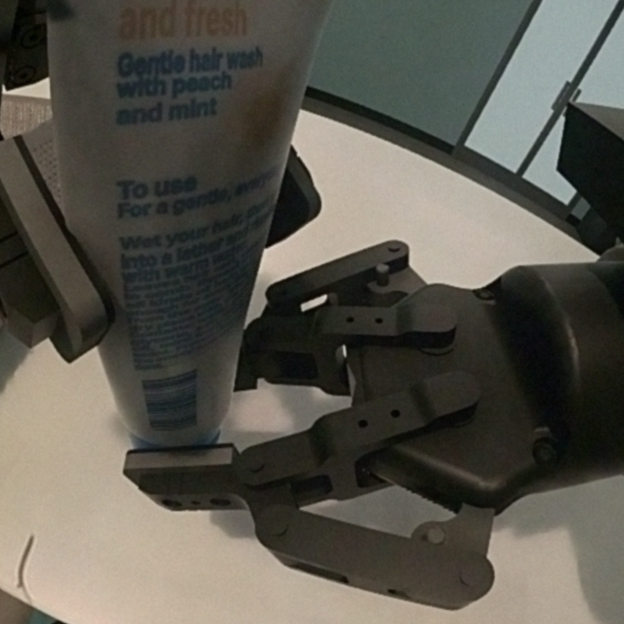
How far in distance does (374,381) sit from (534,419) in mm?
48

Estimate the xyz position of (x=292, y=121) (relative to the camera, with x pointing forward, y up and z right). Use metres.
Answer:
(0.074, 0.036, -0.004)

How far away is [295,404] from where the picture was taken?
0.27 meters

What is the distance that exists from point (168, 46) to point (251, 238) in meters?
0.04

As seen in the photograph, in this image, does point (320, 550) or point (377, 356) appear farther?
point (377, 356)

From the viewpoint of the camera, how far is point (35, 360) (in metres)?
0.23

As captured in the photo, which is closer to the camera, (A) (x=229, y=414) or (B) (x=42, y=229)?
(B) (x=42, y=229)

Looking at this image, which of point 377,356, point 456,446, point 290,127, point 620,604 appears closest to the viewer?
point 290,127

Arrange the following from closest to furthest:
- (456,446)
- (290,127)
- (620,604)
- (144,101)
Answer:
(144,101), (290,127), (456,446), (620,604)

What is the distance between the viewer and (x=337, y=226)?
1.444 ft

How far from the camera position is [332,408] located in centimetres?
27.3

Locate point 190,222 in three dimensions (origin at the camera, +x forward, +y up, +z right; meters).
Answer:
(0.064, 0.015, -0.019)

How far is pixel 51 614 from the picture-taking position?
0.14 m

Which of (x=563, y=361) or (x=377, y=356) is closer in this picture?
(x=563, y=361)

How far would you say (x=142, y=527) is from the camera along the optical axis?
0.18 m

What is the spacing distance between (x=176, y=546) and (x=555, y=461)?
0.586ft

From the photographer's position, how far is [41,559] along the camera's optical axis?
153 mm

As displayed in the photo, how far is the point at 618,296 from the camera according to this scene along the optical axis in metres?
0.10

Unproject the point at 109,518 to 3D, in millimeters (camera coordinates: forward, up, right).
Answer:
(181, -102, -106)

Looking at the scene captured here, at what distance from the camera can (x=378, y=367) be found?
125 millimetres

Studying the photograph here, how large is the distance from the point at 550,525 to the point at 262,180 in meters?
0.32

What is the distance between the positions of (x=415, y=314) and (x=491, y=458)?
0.159ft

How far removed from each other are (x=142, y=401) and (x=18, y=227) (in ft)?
0.17
